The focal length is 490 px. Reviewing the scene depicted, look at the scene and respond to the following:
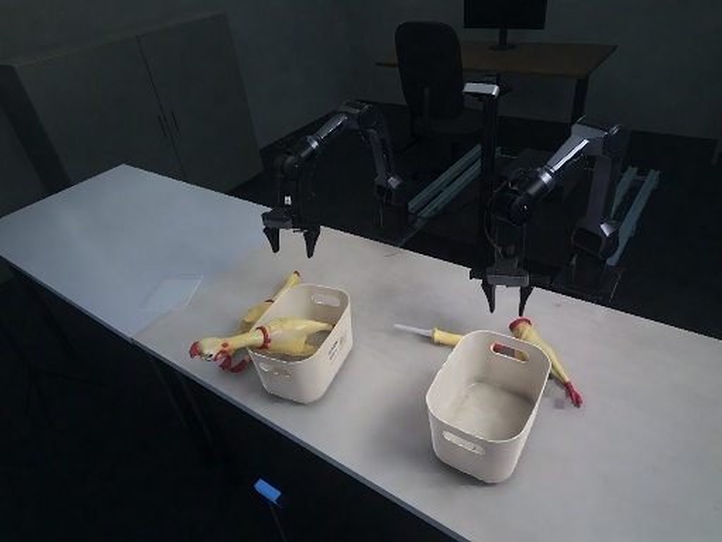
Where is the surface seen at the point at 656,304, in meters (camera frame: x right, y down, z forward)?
(1.391, 0.156, 2.286)

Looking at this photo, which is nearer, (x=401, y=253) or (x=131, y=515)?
(x=401, y=253)

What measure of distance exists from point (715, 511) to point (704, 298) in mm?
1819

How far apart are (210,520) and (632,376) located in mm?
1407

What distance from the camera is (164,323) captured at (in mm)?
1356

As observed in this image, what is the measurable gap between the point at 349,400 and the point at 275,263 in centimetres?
61.6

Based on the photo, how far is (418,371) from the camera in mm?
1118

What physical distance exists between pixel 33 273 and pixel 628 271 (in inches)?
103.61

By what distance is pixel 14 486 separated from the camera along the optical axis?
1.852 meters

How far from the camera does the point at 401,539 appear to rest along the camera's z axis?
5.068 feet

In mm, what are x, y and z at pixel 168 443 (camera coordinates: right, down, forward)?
(-767, 688, 1935)

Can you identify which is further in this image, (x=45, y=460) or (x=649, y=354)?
(x=45, y=460)

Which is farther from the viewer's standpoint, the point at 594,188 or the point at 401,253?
the point at 401,253

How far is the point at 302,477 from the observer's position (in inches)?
69.09

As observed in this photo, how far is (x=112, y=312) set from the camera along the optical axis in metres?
1.426

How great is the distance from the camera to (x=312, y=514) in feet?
5.386

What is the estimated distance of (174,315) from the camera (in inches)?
54.44
